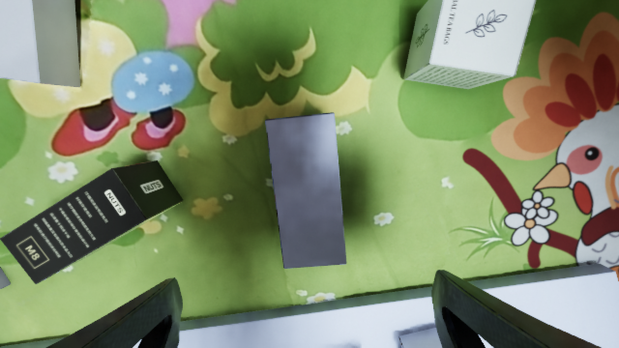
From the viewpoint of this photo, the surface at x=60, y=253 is 148 mm away.
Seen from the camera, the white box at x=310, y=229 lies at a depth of 138 mm.
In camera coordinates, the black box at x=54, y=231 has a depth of 146 mm.
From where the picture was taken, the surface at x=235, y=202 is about 180 mm away.
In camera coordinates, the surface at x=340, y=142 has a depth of 170 mm.
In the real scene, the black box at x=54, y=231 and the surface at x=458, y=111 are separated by 251 mm, point to point.
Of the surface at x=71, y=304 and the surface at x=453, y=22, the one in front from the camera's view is the surface at x=453, y=22.
